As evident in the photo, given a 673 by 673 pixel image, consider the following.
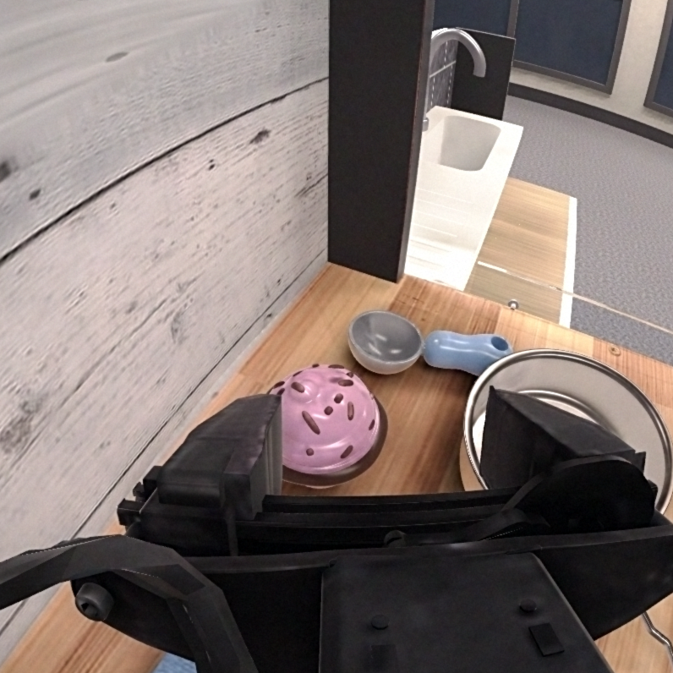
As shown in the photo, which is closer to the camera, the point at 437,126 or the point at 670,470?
the point at 670,470

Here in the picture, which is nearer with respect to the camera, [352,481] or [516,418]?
[516,418]

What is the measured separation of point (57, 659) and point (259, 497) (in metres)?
0.140

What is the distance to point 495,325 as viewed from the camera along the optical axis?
244 mm

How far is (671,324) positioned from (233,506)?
1477 mm

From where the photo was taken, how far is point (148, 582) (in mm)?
25

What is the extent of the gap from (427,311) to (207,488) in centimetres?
20.4

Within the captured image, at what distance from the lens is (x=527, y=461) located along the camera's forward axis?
85 mm

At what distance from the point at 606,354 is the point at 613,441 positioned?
19.3 cm

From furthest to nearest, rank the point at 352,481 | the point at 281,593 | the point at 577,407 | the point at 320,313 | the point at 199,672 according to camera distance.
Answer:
the point at 320,313 → the point at 577,407 → the point at 352,481 → the point at 281,593 → the point at 199,672

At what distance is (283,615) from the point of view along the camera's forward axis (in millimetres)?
51

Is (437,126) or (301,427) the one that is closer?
(301,427)

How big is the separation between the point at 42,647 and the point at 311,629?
0.152 m

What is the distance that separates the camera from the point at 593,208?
1.573 meters

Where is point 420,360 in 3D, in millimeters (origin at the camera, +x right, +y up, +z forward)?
(43, -13, 226)

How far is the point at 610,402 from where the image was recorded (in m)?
0.189

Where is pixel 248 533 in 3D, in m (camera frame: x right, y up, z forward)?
(-0.014, -0.032, 0.068)

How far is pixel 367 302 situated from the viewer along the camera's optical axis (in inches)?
10.07

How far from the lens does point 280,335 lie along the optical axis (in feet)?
0.776

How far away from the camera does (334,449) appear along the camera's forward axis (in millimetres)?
146

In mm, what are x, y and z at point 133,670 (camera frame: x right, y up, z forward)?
(-72, -122, 119)

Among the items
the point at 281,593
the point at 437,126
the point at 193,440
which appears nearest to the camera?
the point at 281,593

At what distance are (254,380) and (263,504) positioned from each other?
0.473ft
